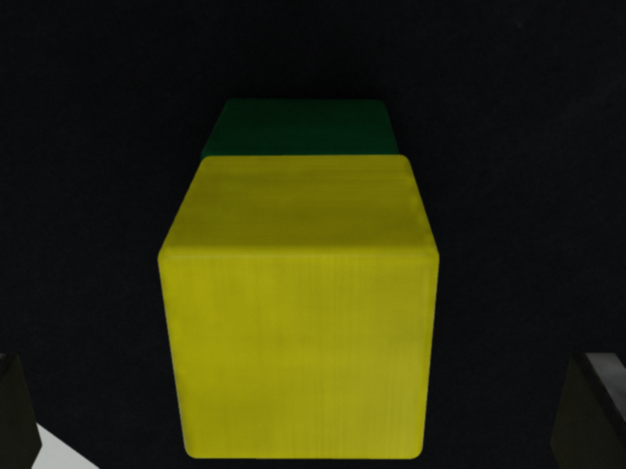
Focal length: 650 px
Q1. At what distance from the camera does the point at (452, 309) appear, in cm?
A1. 23.4 cm or so.

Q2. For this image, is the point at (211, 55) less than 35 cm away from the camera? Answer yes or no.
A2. yes

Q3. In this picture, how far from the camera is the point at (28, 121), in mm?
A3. I'd say 204 mm.

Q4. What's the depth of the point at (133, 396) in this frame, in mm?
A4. It's about 256 mm away.

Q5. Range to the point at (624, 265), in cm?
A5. It's roughly 22.5 cm from the lens.

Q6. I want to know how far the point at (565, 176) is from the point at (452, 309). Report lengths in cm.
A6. Best guess: 6.1 cm.

